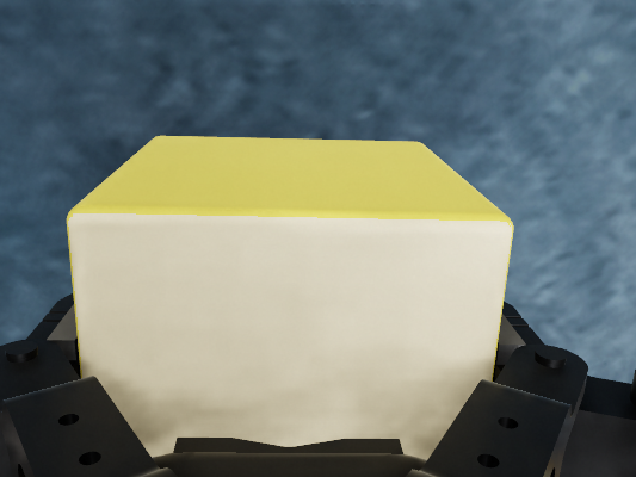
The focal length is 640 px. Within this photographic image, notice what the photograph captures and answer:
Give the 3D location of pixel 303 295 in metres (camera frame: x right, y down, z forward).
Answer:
(-0.002, 0.009, 0.105)

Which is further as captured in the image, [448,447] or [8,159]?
[8,159]

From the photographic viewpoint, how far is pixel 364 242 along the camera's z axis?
0.335 ft

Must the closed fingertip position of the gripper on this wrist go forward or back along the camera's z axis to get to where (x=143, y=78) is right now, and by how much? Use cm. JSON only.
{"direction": "forward", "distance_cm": 3.7}

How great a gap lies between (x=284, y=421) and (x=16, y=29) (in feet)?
0.474

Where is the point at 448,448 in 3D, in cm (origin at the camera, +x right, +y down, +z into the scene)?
(1.5, 2.5, 7.6)

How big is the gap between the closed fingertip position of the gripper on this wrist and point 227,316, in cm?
4.9

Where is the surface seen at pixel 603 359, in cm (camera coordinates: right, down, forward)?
(10.1, 4.3, 23.0)

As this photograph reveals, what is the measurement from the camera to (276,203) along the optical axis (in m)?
0.106

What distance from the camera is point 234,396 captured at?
0.110 meters

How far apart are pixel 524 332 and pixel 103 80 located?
0.139m

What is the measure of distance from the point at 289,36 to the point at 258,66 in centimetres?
1.3

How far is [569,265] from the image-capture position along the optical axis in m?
0.218

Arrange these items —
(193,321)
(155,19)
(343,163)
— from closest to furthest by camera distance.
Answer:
(193,321) < (343,163) < (155,19)

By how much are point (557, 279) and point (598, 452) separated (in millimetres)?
122

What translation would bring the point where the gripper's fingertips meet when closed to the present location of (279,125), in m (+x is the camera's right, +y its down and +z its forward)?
(-0.004, -0.052, 0.044)

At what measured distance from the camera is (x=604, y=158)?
20.7 centimetres

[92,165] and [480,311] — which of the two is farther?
[92,165]

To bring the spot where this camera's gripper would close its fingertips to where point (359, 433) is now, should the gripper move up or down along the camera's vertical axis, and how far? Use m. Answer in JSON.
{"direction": "down", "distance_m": 0.018}

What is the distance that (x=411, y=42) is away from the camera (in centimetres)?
19.2

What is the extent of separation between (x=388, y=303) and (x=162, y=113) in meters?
0.117

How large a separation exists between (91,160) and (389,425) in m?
0.132

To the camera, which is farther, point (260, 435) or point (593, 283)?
point (593, 283)

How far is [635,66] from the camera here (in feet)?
0.652

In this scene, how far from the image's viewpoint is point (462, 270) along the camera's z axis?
10.5cm

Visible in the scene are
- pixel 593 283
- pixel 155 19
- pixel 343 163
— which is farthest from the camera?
pixel 593 283

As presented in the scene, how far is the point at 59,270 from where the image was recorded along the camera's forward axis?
0.208 m
